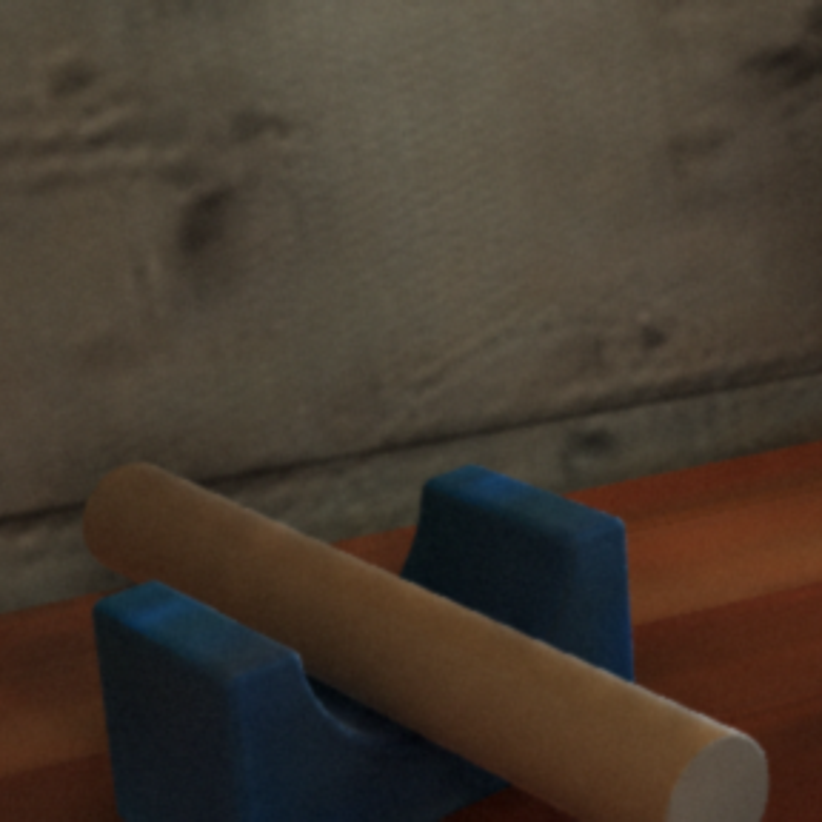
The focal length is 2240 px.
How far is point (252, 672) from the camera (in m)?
0.241
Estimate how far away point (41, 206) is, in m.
0.315
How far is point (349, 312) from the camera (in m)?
0.337
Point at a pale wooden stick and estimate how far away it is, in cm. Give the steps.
Location: (438, 646)
Edges: (396, 721), (450, 601)
Span in the image = sqrt((450 - 396)^2 + (721 - 601)^2) = 132 px
Real span ≈ 1.5 cm
Distance = focal length * real span / span in the image = 2240 * 1.5 / 132 = 25.5 cm
